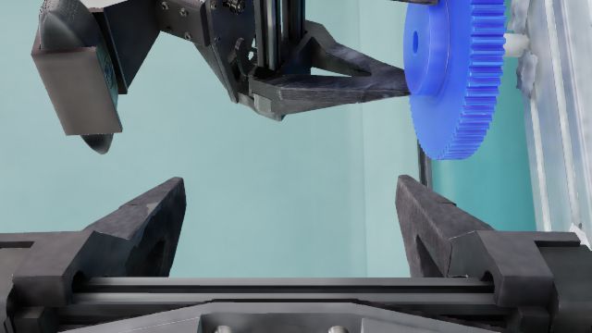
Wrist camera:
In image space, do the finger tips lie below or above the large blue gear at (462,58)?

The finger tips appear below the large blue gear at (462,58) in the picture.

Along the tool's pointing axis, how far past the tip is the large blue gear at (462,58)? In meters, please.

About 0.081 m.

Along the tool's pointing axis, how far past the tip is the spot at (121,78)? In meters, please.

About 0.125 m.

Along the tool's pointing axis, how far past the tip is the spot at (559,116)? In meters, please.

About 0.074 m.

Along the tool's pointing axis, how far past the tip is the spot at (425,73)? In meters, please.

About 0.103 m.

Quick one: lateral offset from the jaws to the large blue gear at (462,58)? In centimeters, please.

Best guess: 7.7 cm to the right.

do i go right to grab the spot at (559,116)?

Yes.

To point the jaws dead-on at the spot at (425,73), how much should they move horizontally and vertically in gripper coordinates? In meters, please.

Go 0.066 m to the right and 0.011 m up.

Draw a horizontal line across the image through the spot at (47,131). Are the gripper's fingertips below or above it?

In the image, the gripper's fingertips are below the spot at (47,131).

